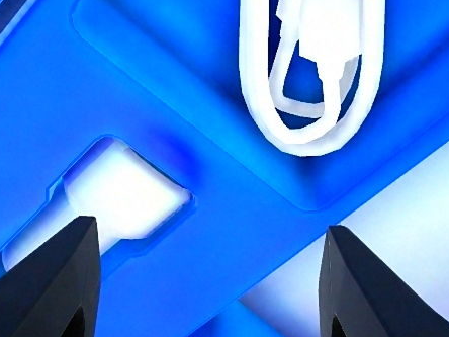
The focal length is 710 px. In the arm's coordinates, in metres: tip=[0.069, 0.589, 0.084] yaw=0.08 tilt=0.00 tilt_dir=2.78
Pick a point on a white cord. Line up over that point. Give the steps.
White cord: at (343, 10)
Where the gripper would land: (219, 89)
Offset right in the image ≈ 0.024 m
Offset up in the image ≈ 0.024 m
Image right, in the arm's axes = (cos(yaw), sin(yaw)) = (cos(0.08), sin(0.08)) = (0.997, 0.080)
Image up, in the arm's axes = (-sin(yaw), cos(yaw)) = (-0.080, 0.997)
Move = offset right * image right + offset up * image up = 0.024 * (0.997, 0.080) + 0.024 * (-0.080, 0.997) = (0.022, 0.026) m
New position = tip + move = (0.069, 0.589) + (0.022, 0.026) = (0.091, 0.615) m
Distance to move = sqrt(0.022^2 + 0.026^2) = 0.034 m
Lined up before moving (within 0.02 m)? 0.034 >= 0.02, so no
